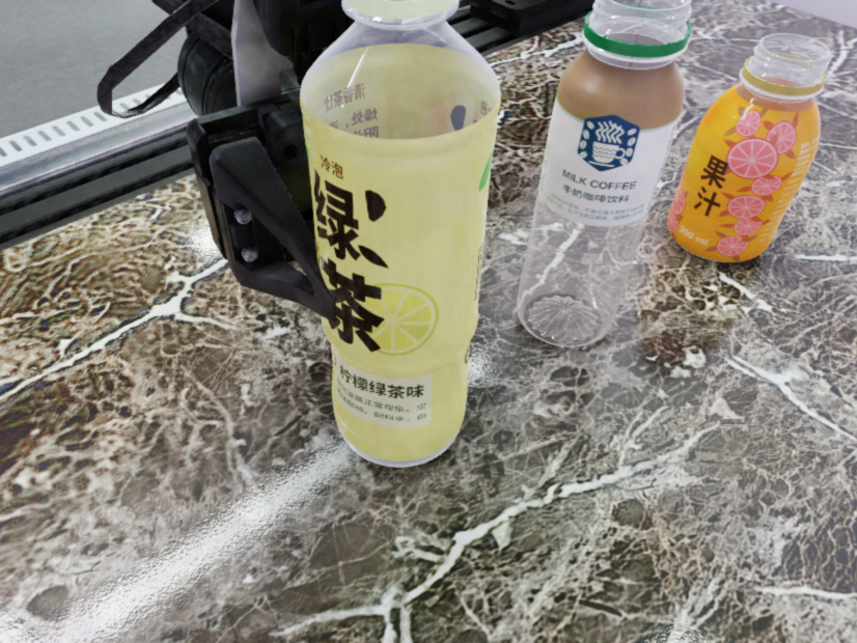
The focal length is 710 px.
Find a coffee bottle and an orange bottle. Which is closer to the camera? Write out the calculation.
Coffee bottle: at (615, 93), depth ~ 28.1 cm
Orange bottle: at (774, 111), depth ~ 36.8 cm
Compare the depths: 28.1 < 36.8
Answer: coffee bottle
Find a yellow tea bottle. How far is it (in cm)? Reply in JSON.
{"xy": [384, 171], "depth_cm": 20.8}
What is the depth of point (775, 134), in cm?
37.1
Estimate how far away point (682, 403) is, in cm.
35.8
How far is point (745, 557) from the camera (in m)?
0.301
